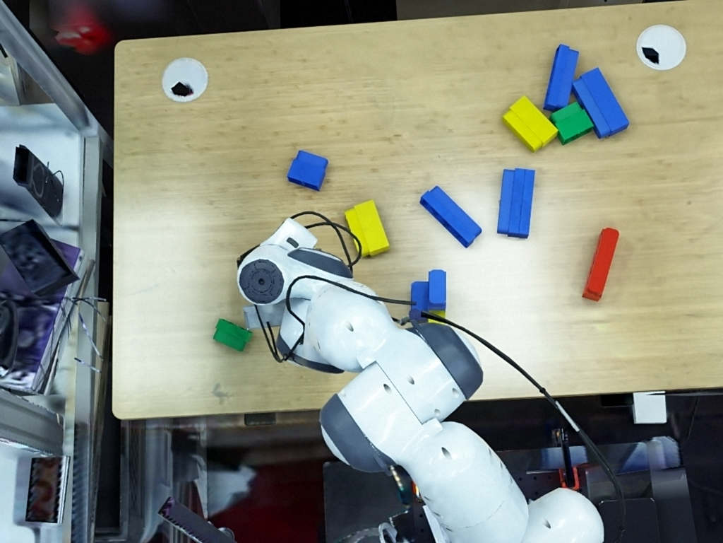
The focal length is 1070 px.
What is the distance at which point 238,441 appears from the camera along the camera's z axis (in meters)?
2.74

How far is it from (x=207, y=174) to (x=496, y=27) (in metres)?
0.64

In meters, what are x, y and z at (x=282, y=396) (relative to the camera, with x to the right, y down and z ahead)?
(-0.146, 0.230, 1.974)

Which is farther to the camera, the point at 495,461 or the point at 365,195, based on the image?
the point at 365,195

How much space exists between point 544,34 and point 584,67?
0.10 meters

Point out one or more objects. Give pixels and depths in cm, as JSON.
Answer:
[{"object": "long blue building block", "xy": [594, 95], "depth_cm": 203.7}, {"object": "yellow building block", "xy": [522, 111], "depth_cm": 203.9}, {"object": "green building block", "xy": [577, 119], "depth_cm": 202.9}, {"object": "grommet cap", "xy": [195, 83], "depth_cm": 212.4}]

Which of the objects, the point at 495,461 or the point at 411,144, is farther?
the point at 411,144

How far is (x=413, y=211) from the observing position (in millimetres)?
2040

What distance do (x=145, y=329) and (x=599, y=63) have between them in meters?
1.01

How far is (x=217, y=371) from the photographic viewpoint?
6.536 feet

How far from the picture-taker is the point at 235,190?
2.07 meters

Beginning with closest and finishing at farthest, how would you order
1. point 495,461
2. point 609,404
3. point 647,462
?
point 495,461, point 647,462, point 609,404

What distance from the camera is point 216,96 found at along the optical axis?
211.8cm

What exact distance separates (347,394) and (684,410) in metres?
1.61

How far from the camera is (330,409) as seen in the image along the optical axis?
1322 millimetres

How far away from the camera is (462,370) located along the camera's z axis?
1.31 meters

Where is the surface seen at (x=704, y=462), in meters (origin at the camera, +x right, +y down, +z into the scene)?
(0.849, 0.471, 2.658)

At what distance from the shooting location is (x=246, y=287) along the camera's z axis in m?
1.63
